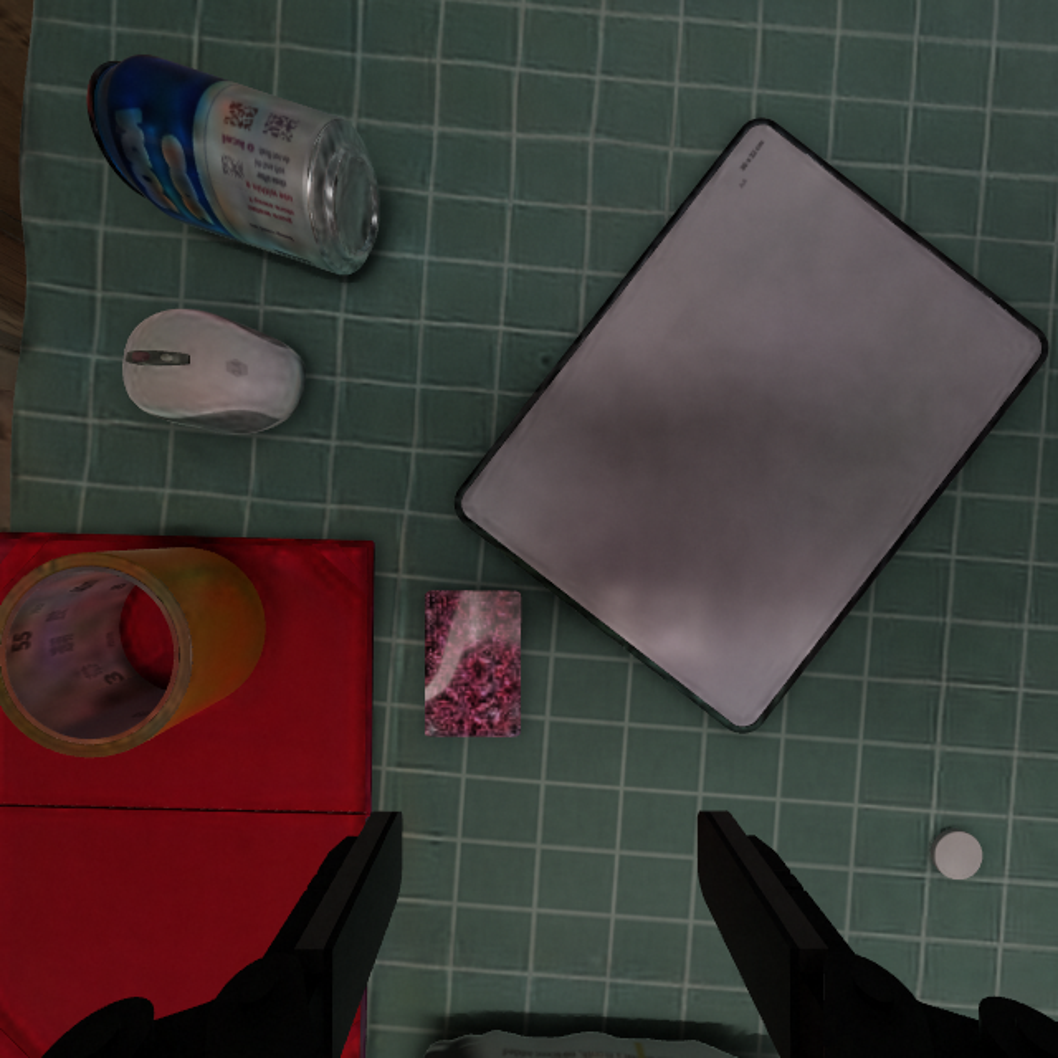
### Please tell me how long the pink card located at (465, 667) is. Roughly is fine. Tell me briefly.
Roughly 9 cm at its longest.

### How wide does the silver-grey rounded rectangle located at (822, 400) measure? Roughly is fine. Tell me briefly.
Around 30 cm across.

### What depth would a depth sensor at the camera report for the yellow tape roll located at (222, 619)? Roughly is fine. Tell me briefly.
Somewhere near 20 cm.

### Does the pink card located at (465, 667) stretch wider than 8 cm?
no

### how wide is the white computer mouse located at (242, 364), more than 3.8 cm?
yes

